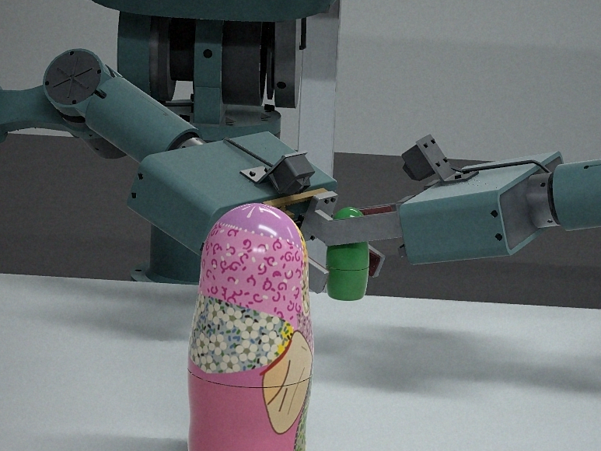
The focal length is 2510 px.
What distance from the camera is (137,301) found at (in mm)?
1960

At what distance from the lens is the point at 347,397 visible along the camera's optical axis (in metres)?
1.745

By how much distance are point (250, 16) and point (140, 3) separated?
9.2cm

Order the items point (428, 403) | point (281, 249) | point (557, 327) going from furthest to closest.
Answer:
1. point (557, 327)
2. point (428, 403)
3. point (281, 249)

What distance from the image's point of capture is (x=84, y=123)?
6.448ft

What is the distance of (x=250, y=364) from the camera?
1.527 meters

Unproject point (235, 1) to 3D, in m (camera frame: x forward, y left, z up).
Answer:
(2.081, 0.054, 0.185)

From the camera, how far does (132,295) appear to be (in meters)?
1.975

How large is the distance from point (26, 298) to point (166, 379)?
8.87 inches

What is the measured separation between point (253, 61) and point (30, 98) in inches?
9.59

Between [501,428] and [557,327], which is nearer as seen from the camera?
[501,428]

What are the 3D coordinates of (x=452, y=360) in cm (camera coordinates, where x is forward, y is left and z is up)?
(184.4, -11.2, -9.9)

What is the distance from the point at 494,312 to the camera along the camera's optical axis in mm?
1977

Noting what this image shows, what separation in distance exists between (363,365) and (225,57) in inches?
17.27

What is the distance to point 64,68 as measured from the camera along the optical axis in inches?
77.09

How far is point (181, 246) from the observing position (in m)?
2.215

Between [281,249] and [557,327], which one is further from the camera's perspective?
[557,327]
